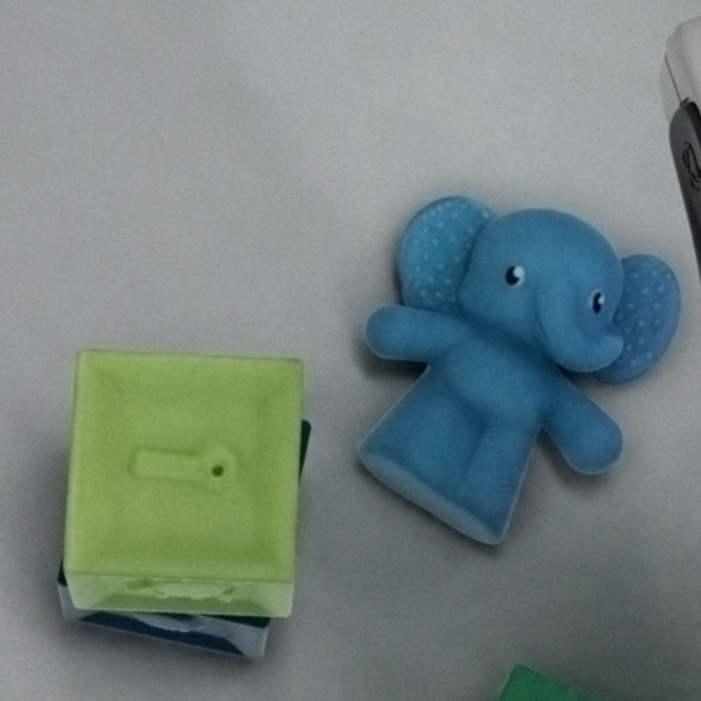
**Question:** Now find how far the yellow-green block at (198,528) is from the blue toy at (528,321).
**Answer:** 13.4 cm.

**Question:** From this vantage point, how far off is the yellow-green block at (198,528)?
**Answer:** 73.1 cm.

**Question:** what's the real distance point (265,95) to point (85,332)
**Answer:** 8.4 cm.

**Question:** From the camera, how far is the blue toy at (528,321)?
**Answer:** 82.5 cm.

